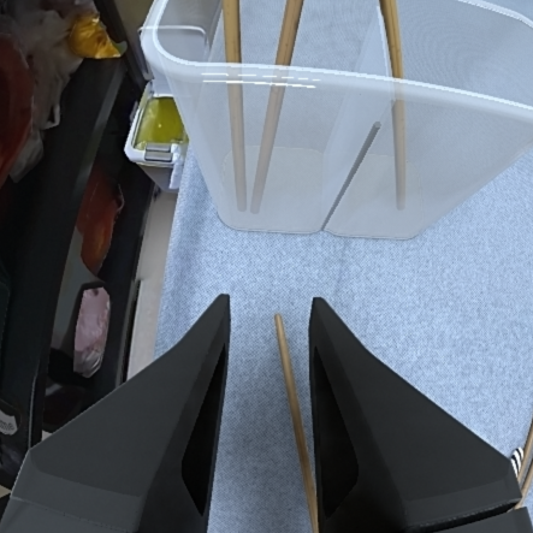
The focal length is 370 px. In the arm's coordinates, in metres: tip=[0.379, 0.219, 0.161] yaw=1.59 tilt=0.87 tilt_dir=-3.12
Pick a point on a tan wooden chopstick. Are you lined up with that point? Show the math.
Tan wooden chopstick: pixel (286, 371)
Where the gripper would land if lowered vertically: (265, 327)
Offset right in the picture: about 0.014 m
Offset up in the picture: about -0.027 m
Picture right, in the arm's axes = (cos(yaw), sin(yaw)) = (cos(1.59), sin(1.59)) = (-0.019, 1.000)
Picture up, in the arm's axes = (-sin(yaw), cos(yaw)) = (-1.000, -0.019)
Move = offset right * picture right + offset up * picture up = 0.014 * (-0.019, 1.000) + (-0.027) * (-1.000, -0.019) = (0.027, 0.015) m
New position = tip + move = (0.379, 0.219) + (0.027, 0.015) = (0.406, 0.234) m
Length of the move = sqrt(0.027^2 + 0.015^2) = 0.031 m
Lined up (within 0.02 m)? 0.031 >= 0.02, so no
